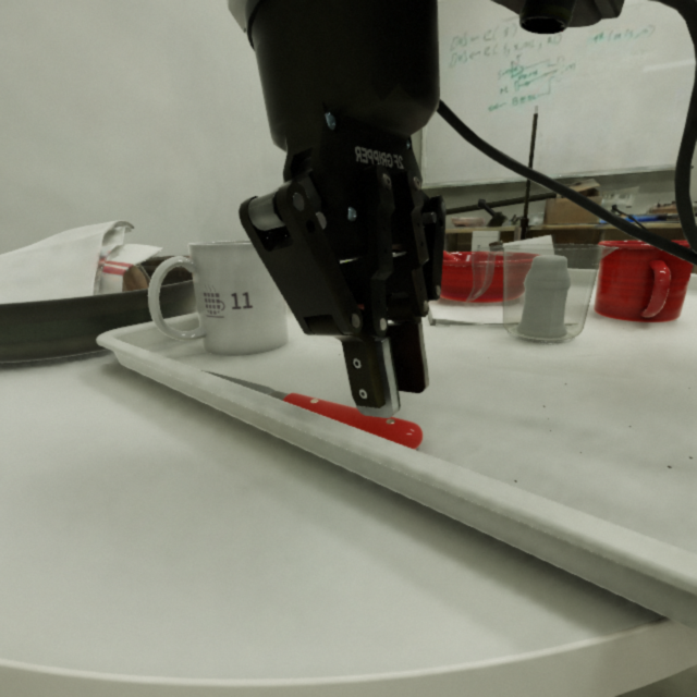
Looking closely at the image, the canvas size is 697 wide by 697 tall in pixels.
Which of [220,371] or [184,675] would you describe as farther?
[220,371]

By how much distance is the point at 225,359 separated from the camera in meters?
0.333

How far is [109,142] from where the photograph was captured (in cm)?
79.5

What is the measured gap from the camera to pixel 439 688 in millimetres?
105

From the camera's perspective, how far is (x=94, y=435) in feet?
0.745

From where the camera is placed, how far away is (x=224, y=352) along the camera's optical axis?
34.1 cm

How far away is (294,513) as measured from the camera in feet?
0.527

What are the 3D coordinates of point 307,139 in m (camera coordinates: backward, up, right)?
(-0.146, 0.078, -0.015)

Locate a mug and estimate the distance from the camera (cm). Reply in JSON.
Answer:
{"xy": [243, 314], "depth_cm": 33.1}

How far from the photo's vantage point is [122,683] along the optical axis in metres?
0.103

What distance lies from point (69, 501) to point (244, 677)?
0.119 metres

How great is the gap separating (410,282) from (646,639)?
0.152 m

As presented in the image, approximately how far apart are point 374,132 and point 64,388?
0.943ft

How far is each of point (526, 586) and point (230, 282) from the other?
281 millimetres

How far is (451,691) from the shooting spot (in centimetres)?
10.5

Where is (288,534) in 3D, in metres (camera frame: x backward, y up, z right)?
(-0.150, -0.071, -0.023)

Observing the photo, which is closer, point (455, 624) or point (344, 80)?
point (455, 624)

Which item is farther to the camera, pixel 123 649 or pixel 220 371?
pixel 220 371

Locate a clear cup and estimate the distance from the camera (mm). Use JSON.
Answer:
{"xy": [552, 271], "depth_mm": 323}
